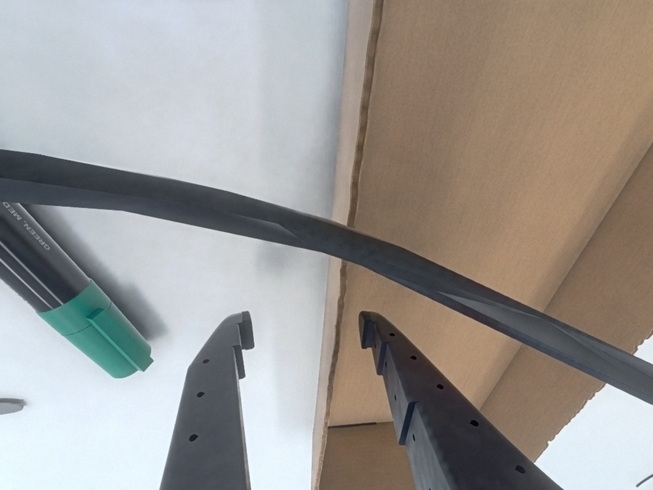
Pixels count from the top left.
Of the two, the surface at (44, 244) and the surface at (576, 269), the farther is the surface at (576, 269).
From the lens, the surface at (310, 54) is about 8 cm away.
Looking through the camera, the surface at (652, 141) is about 11 cm away.
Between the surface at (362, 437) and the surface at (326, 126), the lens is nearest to the surface at (326, 126).
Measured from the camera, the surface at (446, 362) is 16 cm away.
